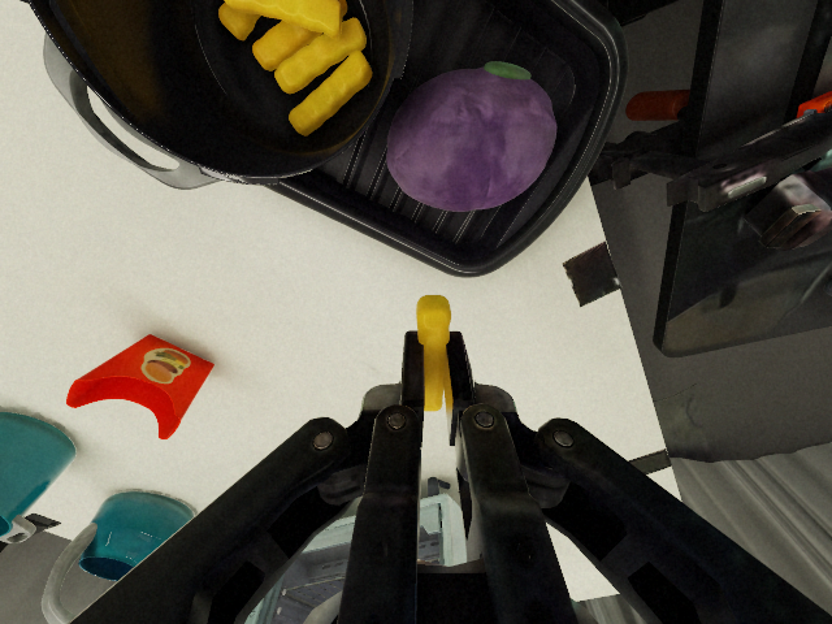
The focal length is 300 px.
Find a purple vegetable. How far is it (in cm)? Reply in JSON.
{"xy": [485, 121], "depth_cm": 13.5}
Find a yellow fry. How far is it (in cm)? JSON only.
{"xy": [317, 59], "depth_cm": 15.7}
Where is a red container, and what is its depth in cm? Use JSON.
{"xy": [150, 375], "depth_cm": 25.1}
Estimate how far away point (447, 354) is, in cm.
10.4
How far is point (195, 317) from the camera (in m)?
0.269
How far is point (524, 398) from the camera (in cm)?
33.0
